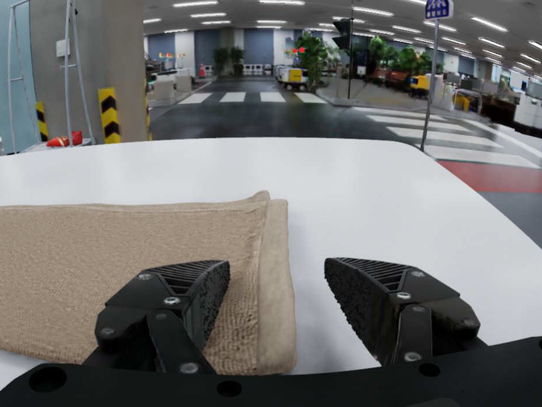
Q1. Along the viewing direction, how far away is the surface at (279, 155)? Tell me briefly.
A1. Around 38.3 cm.

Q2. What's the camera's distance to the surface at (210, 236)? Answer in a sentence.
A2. I'd estimate 20.1 cm.

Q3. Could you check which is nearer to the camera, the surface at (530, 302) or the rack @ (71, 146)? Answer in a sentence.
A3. The nearer one is the surface at (530, 302).

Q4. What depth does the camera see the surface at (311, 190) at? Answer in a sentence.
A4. The camera is 29.3 cm from the surface at (311, 190).

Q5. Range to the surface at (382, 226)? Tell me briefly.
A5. 23.6 cm from the camera.

